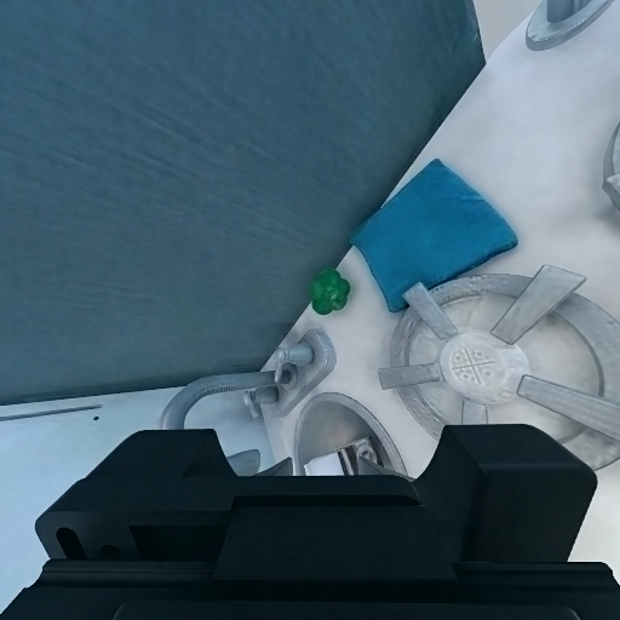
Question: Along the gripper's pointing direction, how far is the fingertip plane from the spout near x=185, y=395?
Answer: In the gripper's forward direction, the gap from the tips to the spout near x=185, y=395 measures 5.5 cm.

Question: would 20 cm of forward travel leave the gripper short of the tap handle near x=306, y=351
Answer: No.

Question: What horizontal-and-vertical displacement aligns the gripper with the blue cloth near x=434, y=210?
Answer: To line the gripper up with the blue cloth, it should move 9.4 cm right and 16.7 cm up.

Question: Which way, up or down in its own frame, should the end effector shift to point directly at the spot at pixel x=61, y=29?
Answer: In the tool frame, pointing straight at the spot at pixel x=61, y=29 requires the gripper to move up.

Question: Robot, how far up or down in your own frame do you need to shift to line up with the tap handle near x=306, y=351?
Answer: On the wrist cam picture, the tap handle near x=306, y=351 is away from where the fingers aim, vertically, by 1.9 cm up.

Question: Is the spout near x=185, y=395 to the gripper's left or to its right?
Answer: The side of the gripper that the spout near x=185, y=395 is on is the left.

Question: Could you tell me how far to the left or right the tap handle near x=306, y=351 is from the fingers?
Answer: Centering the tool tip on the tap handle near x=306, y=351 calls for a sideways translation of 1.6 cm left.

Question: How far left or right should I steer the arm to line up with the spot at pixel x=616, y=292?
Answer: To line the gripper up with the spot at pixel x=616, y=292, it needs to move 15.2 cm right.

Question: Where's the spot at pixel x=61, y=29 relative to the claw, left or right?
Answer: For alignment with the spot at pixel x=61, y=29, the direction of travel is left.

